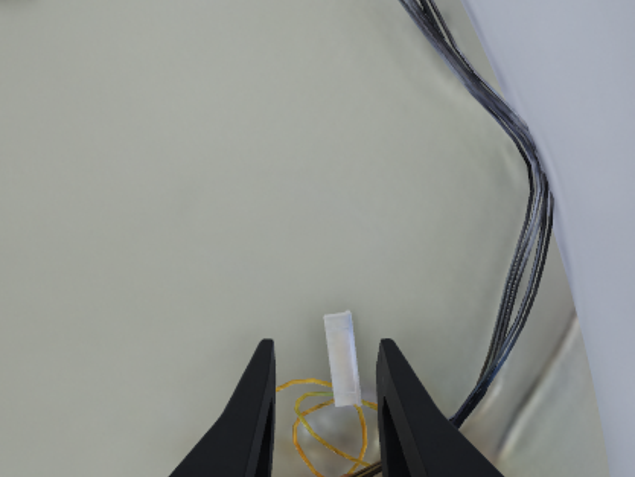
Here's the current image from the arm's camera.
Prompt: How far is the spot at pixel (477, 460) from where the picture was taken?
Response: 81 mm, roughly.

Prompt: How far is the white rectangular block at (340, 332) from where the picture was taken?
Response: 149 mm, roughly.

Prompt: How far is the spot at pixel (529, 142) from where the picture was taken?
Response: 145 mm, roughly.

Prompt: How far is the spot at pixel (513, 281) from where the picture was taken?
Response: 148 mm, roughly.

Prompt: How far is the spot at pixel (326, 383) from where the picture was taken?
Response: 153 mm, roughly.

